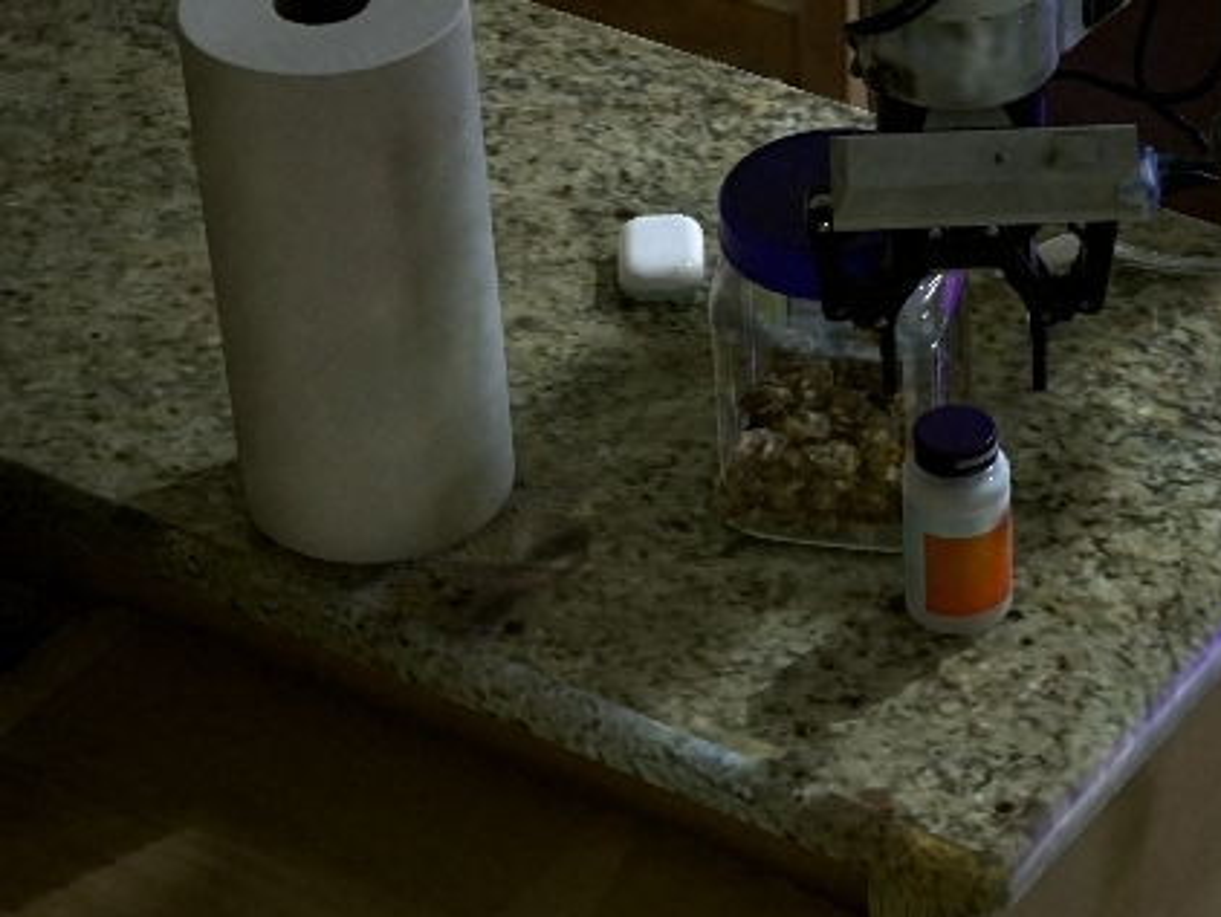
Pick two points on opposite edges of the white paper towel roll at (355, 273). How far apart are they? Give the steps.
Real span ≈ 13.4 cm
Edges: (214, 288), (494, 259)
Span in the image = √((494 − 214)² + (288 − 259)²) = 281 px
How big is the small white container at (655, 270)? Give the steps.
Real span ≈ 4.4 cm
Edges: (619, 257), (703, 257)
Span in the image = 703 − 619 = 84 px
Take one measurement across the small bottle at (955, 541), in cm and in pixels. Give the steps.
Real span ≈ 5.0 cm
Edges: (903, 543), (1009, 540)
Span in the image = √((1009 − 903)² + (543 − 540)²) = 106 px
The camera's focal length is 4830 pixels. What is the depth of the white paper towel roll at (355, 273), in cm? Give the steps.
Depth = focal length × real span / span in the image = 4830 × 13.4 / 281 = 230.3 cm
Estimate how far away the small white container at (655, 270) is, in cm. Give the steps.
Depth = focal length × real span / span in the image = 4830 × 4.4 / 84 = 253.0 cm
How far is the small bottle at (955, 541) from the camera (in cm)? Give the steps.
Depth = focal length × real span / span in the image = 4830 × 5.0 / 106 = 227.8 cm
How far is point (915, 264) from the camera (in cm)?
216.9
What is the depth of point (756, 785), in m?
2.223
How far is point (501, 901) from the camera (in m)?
2.295
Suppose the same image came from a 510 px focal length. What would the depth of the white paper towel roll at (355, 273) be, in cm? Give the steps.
Depth = focal length × real span / span in the image = 510 × 13.4 / 281 = 24.3 cm
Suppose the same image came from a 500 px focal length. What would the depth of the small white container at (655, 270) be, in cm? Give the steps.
Depth = focal length × real span / span in the image = 500 × 4.4 / 84 = 26.2 cm
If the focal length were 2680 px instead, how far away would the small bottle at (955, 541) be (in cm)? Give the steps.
Depth = focal length × real span / span in the image = 2680 × 5.0 / 106 = 126.4 cm
